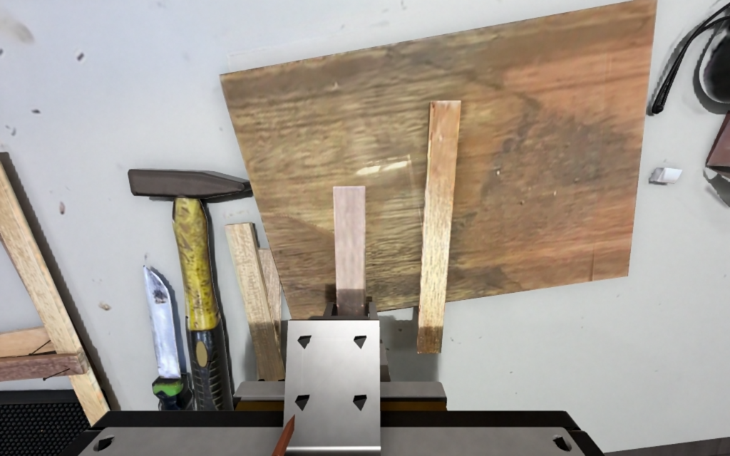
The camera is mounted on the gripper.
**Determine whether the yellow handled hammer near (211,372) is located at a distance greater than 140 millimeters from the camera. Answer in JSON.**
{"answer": true}

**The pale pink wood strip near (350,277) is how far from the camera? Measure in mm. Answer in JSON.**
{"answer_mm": 169}

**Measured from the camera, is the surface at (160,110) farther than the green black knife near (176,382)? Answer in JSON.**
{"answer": false}

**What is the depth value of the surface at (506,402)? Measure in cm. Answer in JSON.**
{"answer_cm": 27.6}

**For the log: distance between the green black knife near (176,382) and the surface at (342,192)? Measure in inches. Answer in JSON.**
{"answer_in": 10.0}

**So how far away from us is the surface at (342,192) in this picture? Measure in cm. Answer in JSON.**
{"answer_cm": 15.5}

